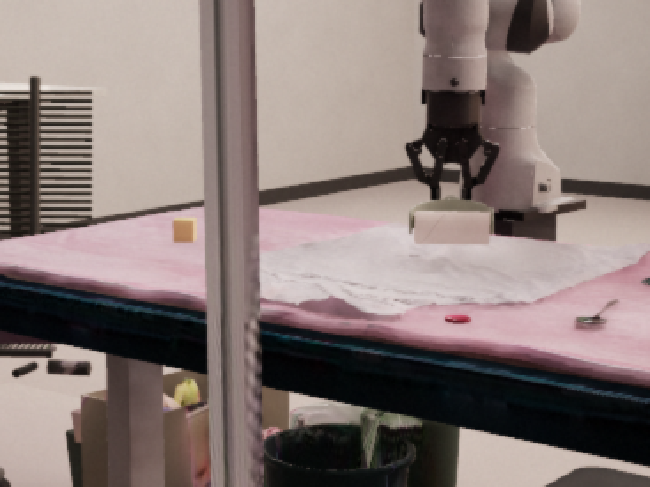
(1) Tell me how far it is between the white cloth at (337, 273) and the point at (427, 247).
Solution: 0.8 feet
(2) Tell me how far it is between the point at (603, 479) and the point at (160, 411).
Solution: 3.3 feet
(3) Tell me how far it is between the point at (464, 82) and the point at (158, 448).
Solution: 2.6 feet
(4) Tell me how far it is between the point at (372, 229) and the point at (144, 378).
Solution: 1.4 feet
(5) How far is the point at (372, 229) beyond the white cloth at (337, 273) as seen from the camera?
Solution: 1.1 feet
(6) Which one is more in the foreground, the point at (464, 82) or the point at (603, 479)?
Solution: the point at (464, 82)
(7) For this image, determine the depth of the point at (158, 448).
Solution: 7.5 feet
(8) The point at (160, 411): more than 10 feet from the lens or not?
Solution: no
